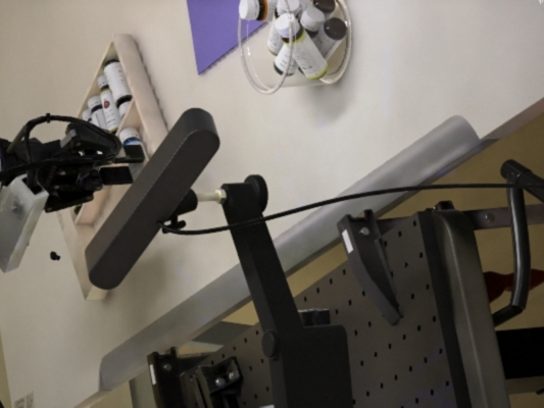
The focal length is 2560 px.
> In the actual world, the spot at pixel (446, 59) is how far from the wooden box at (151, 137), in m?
0.62
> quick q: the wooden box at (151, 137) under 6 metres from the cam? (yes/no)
yes
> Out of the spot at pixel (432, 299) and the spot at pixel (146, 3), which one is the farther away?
spot at pixel (146, 3)
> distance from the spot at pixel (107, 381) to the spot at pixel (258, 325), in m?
0.56
